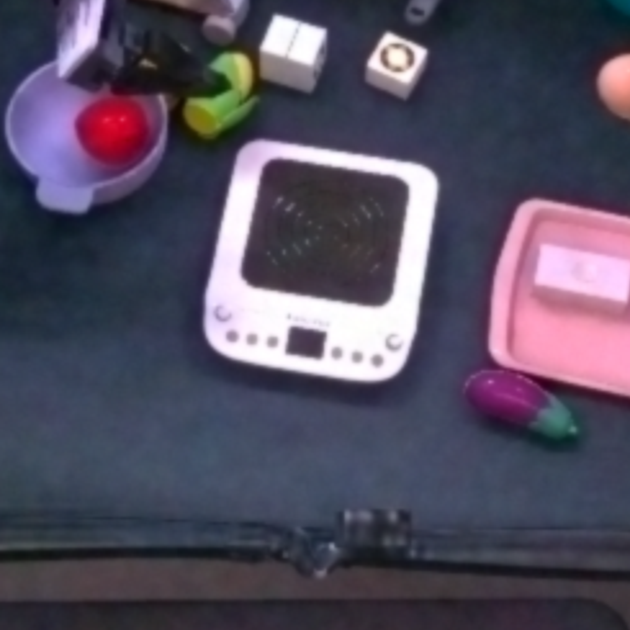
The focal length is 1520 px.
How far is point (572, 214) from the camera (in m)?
1.180
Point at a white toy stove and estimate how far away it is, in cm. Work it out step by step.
Position in the image: (304, 212)
Opposite edges: (216, 246), (423, 279)
Size in the image = sqrt((423 - 216)^2 + (279 - 246)^2) = 210 px
Physical size ≈ 15.5 cm
Distance from the camera = focal length * physical size / size in the image = 1520 * 15.5 / 210 = 112.2 cm
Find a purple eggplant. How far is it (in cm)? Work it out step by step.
Position in the image: (510, 397)
Opposite edges: (468, 381), (570, 419)
Size in the image = sqrt((570 - 468)^2 + (419 - 381)^2) = 109 px
Physical size ≈ 7.8 cm
Distance from the camera = focal length * physical size / size in the image = 1520 * 7.8 / 109 = 108.8 cm
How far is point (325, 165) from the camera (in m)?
1.154
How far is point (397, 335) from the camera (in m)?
1.101
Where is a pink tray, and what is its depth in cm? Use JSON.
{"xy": [536, 343], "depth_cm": 114.2}
